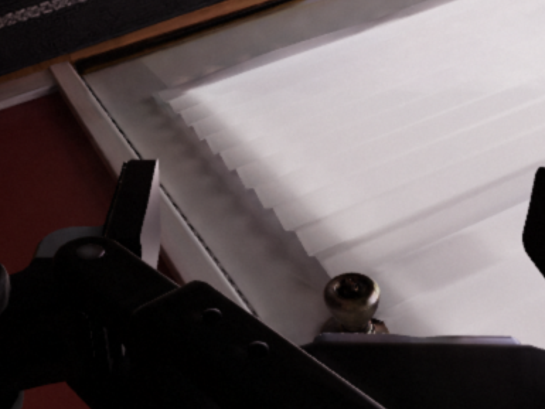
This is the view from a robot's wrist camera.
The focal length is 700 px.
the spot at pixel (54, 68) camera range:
127.0 centimeters
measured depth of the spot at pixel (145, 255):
13.0 centimeters
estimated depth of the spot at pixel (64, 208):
89.1 centimeters
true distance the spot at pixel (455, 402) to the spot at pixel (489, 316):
55.4 centimeters
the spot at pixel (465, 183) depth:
78.2 centimeters
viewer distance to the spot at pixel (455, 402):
9.0 centimeters
